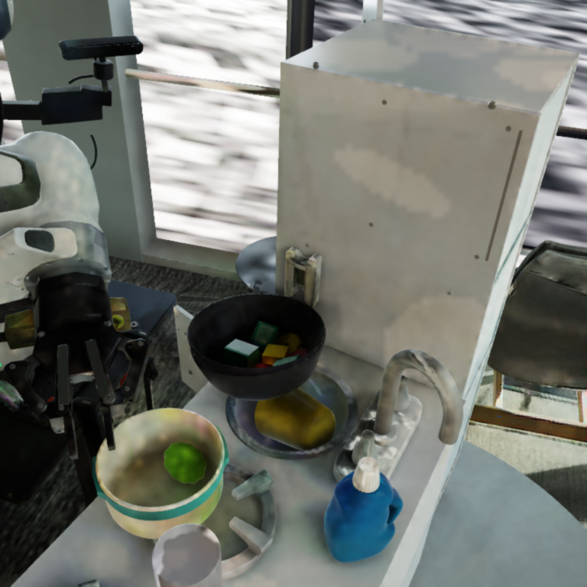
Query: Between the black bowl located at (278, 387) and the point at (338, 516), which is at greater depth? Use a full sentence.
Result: Of the black bowl located at (278, 387) and the point at (338, 516), the one farther from the camera is the black bowl located at (278, 387).
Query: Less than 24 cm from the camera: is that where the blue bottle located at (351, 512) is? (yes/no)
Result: No.
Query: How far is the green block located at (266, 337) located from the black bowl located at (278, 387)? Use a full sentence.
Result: Going straight from the green block located at (266, 337) to the black bowl located at (278, 387) covers 10.9 cm.
